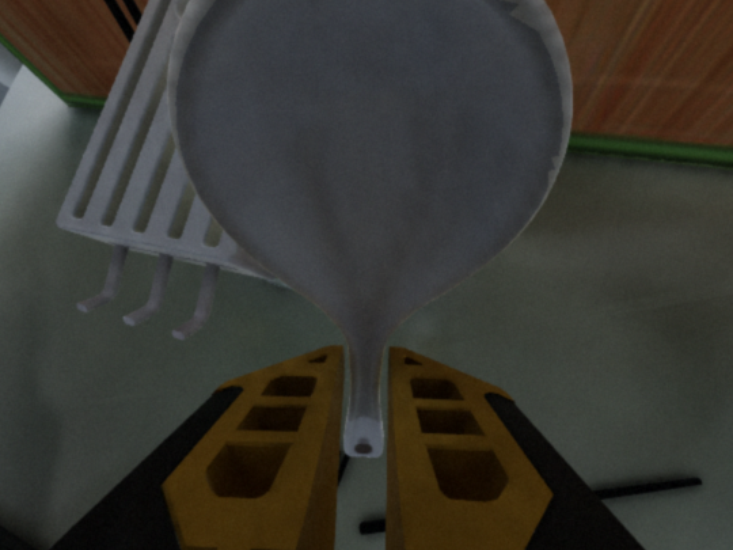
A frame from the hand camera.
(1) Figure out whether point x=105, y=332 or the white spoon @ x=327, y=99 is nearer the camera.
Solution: the white spoon @ x=327, y=99
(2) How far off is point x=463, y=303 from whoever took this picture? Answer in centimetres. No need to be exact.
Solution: 25 cm
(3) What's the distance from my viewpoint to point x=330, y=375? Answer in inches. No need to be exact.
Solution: 3 in
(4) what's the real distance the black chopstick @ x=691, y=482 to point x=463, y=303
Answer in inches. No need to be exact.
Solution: 7 in
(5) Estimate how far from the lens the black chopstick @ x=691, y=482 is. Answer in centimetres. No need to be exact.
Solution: 20 cm
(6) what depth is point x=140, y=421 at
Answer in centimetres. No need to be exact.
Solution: 30 cm
